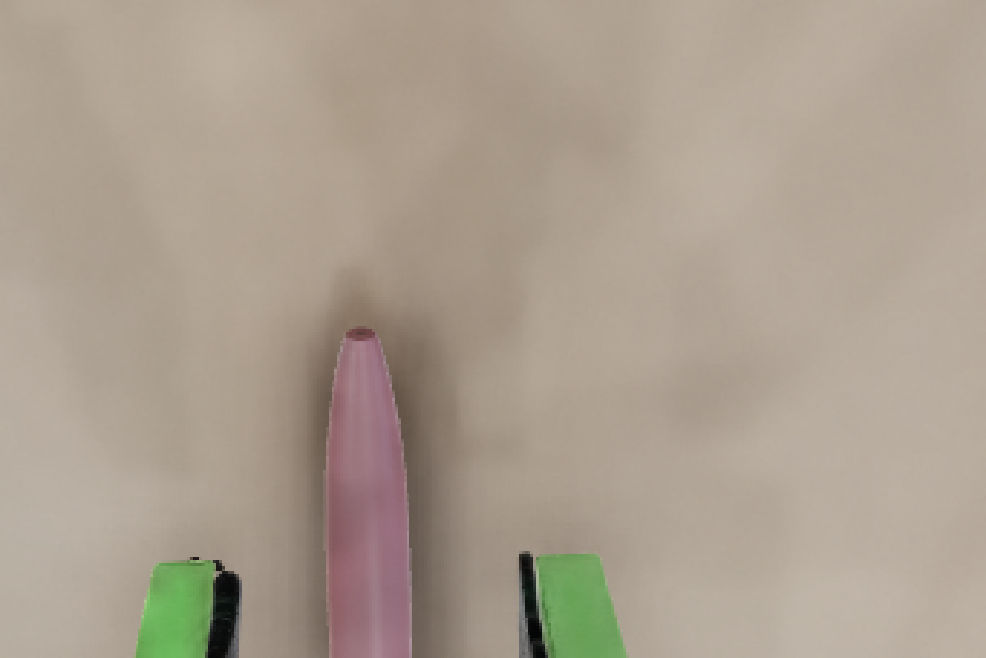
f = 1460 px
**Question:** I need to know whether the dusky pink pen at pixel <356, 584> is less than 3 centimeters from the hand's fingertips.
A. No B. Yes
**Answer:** B. Yes

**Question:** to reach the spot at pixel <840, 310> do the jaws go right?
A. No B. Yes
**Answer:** B. Yes

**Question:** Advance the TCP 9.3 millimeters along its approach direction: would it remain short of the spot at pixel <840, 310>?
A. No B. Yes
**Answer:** B. Yes

